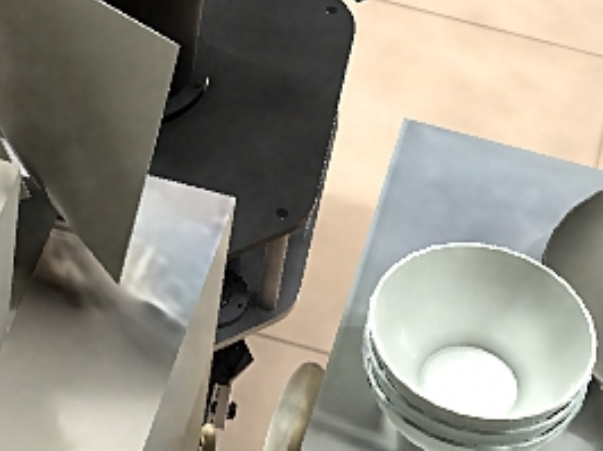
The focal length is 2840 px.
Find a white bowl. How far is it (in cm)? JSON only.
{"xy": [436, 316], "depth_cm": 217.4}
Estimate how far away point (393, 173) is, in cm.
236.7
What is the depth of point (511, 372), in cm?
216.1
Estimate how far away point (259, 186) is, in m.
2.888
